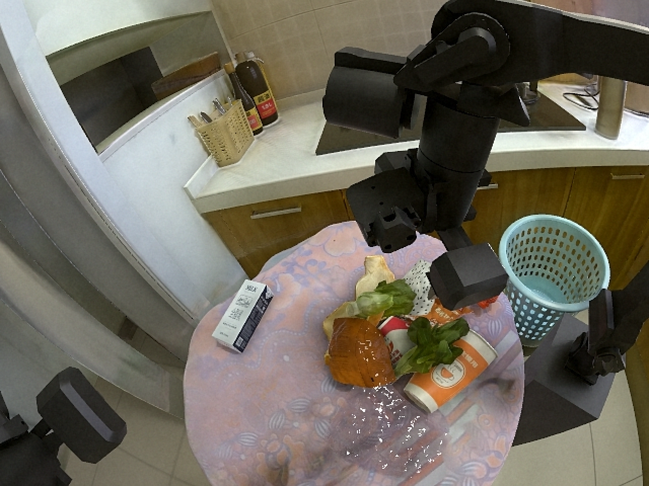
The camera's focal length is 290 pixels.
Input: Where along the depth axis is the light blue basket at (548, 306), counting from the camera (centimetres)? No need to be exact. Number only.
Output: 44
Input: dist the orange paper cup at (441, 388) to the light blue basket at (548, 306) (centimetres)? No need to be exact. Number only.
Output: 31
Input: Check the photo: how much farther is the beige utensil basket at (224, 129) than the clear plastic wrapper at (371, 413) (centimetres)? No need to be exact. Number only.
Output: 41
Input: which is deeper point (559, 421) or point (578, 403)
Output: point (559, 421)
